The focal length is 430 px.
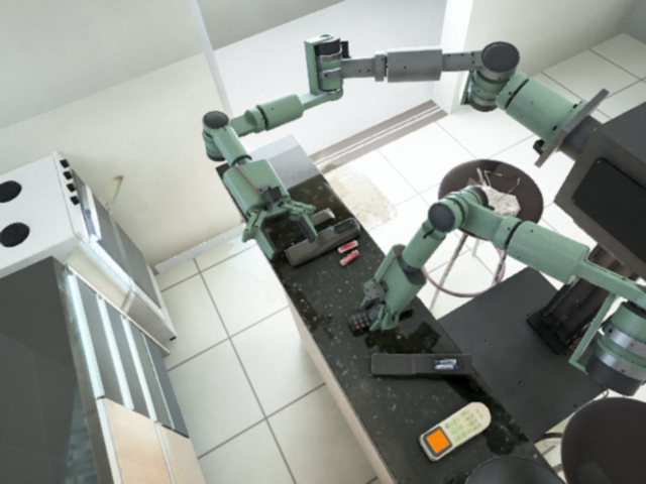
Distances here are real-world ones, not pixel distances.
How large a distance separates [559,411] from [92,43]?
2.05 metres

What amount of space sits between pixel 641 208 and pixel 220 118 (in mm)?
835

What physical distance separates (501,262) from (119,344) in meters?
1.57

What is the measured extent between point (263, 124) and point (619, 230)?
0.77 metres

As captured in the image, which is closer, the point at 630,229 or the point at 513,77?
the point at 630,229

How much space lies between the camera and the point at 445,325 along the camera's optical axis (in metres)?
1.73

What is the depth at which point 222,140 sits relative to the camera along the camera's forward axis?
850 millimetres

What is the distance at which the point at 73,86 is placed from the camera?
1.49 meters

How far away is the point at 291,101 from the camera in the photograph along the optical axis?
3.168 feet

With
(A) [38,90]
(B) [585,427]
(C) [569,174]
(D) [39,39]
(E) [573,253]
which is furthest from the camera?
(A) [38,90]

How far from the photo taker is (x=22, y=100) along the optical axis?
1.44 m

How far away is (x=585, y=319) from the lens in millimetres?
1448

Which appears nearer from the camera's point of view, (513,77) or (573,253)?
(573,253)

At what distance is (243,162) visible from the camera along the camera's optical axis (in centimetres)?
83.1

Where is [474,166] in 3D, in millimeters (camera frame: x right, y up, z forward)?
(617, 305, 1733)

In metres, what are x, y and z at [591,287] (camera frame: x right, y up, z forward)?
(0.862, -0.147, 1.366)

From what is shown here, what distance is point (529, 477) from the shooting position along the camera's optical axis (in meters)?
0.60
